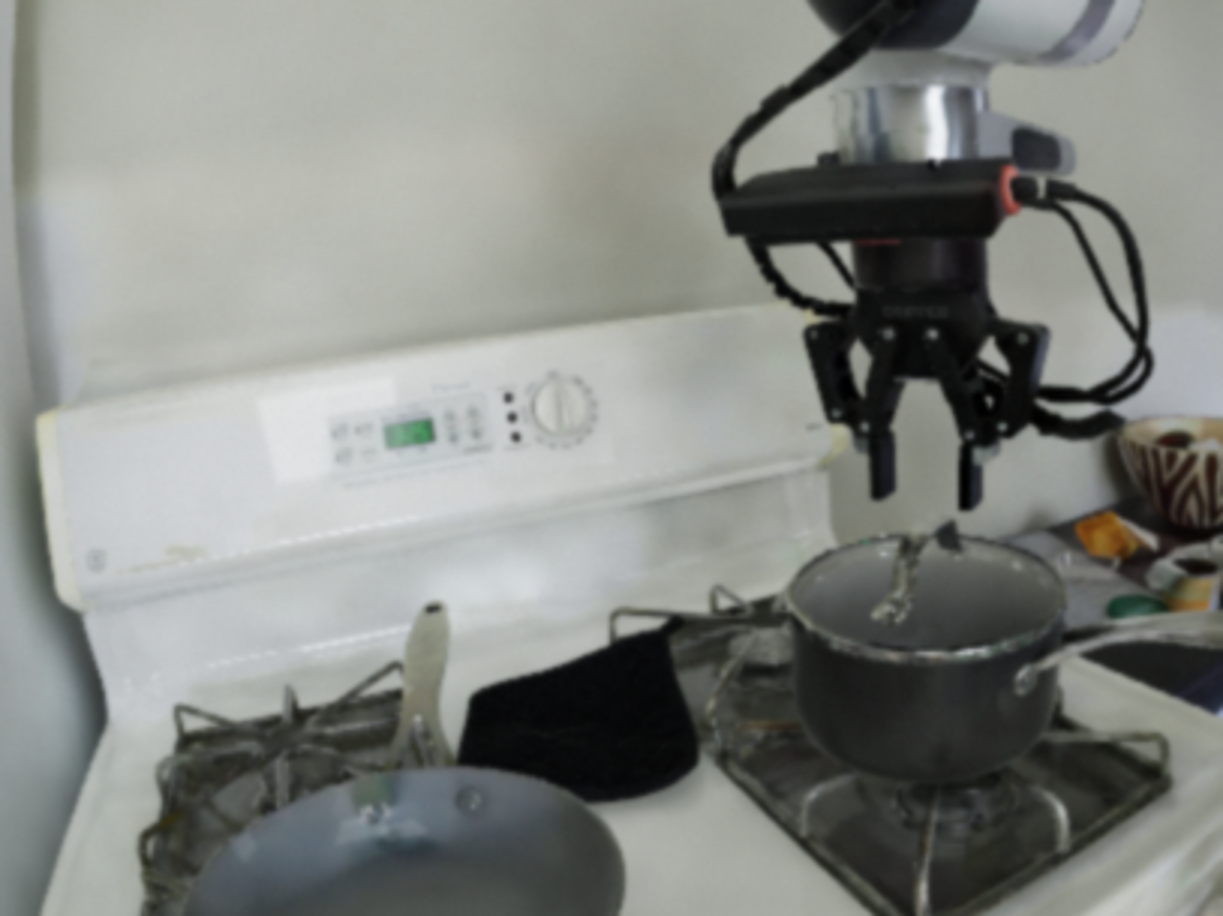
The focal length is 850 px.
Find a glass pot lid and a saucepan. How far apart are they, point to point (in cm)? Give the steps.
Glass pot lid: at (857, 608), depth ≈ 46.5 cm
Saucepan: at (881, 698), depth ≈ 42.8 cm
Offset across the image ≈ 4.3 cm
Depth offset = 46.5 − 42.8 = 3.7 cm
Distance = √(offset across the image² + depth offset²) = √(4.3² + 3.7²) = 5.7 cm
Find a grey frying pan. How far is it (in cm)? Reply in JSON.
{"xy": [497, 896], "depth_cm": 36.8}
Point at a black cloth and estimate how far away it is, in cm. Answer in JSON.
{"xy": [611, 719], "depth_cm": 60.2}
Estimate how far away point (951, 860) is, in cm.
45.2
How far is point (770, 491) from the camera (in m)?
0.894
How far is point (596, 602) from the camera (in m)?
0.809
